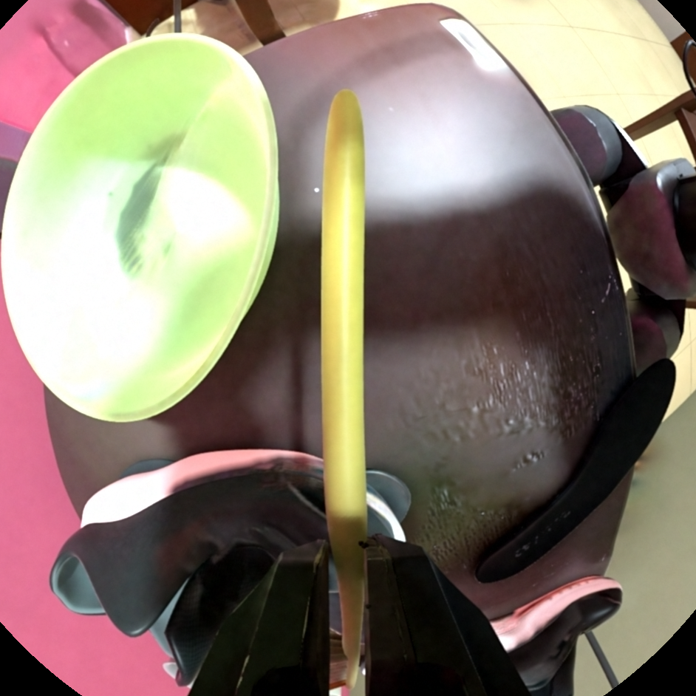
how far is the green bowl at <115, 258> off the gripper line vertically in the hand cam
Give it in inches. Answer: Up: 4.8 inches
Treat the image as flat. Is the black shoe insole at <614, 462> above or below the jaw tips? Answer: Above
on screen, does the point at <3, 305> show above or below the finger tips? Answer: Above
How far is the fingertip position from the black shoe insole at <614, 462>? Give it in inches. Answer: ~10.7 inches
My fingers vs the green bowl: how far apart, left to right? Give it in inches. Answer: Left: 6.6 inches
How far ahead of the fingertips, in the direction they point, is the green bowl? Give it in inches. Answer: ~3.9 inches
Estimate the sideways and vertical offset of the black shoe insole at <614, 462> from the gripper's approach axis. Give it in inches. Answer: Right: 9.4 inches; down: 1.9 inches
